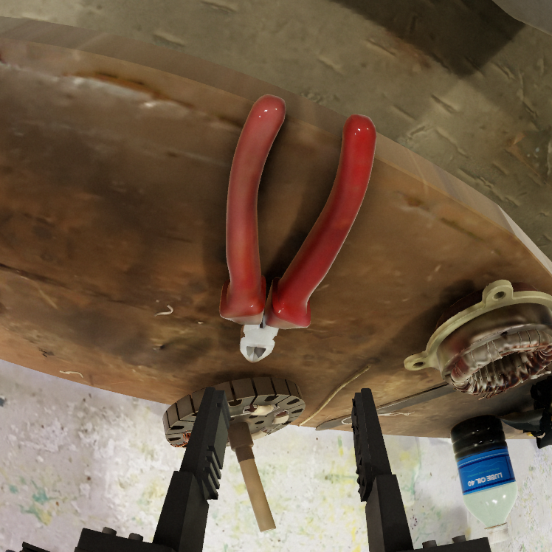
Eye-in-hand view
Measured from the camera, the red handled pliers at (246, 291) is 18.4 cm away.
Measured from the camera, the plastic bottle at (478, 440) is 39.5 cm away.
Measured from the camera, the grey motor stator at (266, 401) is 28.3 cm away.
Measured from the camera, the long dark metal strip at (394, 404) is 36.1 cm away.
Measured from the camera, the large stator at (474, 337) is 20.0 cm away.
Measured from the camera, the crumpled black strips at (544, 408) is 33.4 cm away.
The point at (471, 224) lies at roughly 17.5 cm from the camera.
